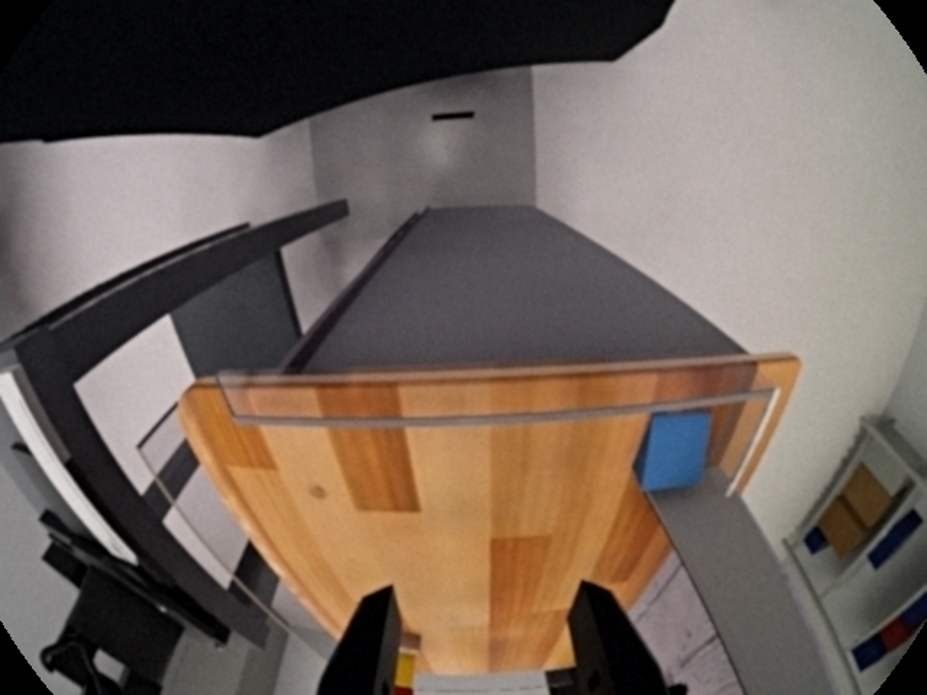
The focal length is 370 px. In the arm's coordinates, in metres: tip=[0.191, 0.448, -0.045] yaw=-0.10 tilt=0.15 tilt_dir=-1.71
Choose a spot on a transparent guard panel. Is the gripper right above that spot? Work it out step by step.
Transparent guard panel: at (507, 420)
Going straight down, the gripper lands at: (482, 483)
Offset right in the picture ≈ 0.005 m
Offset up in the picture ≈ 0.052 m
Picture right, in the arm's axes = (cos(yaw), sin(yaw)) = (cos(-0.10), sin(-0.10)) = (0.995, -0.100)
Picture up, in the arm's axes = (-sin(yaw), cos(yaw)) = (0.100, 0.995)
Move = offset right * picture right + offset up * picture up = 0.005 * (0.995, -0.100) + 0.052 * (0.100, 0.995) = (0.010, 0.051) m
Target = tip + move = (0.191, 0.448) + (0.010, 0.051) = (0.201, 0.499) m
Length of the move = sqrt(0.010^2 + 0.051^2) = 0.052 m
Lined up (within 0.02 m)? 0.052 >= 0.02, so no
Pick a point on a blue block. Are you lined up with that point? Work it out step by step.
Blue block: at (668, 442)
Going straight down, the gripper lands at: (482, 483)
Offset right in the picture ≈ 0.072 m
Offset up in the picture ≈ 0.023 m
Picture right, in the arm's axes = (cos(yaw), sin(yaw)) = (cos(-0.10), sin(-0.10)) = (0.995, -0.100)
Picture up, in the arm's axes = (-sin(yaw), cos(yaw)) = (0.100, 0.995)
Move = offset right * picture right + offset up * picture up = 0.072 * (0.995, -0.100) + 0.023 * (0.100, 0.995) = (0.074, 0.016) m
Target = tip + move = (0.191, 0.448) + (0.074, 0.016) = (0.265, 0.464) m
Length of the move = sqrt(0.074^2 + 0.016^2) = 0.076 m
Lined up (within 0.02 m)? 0.076 >= 0.02, so no
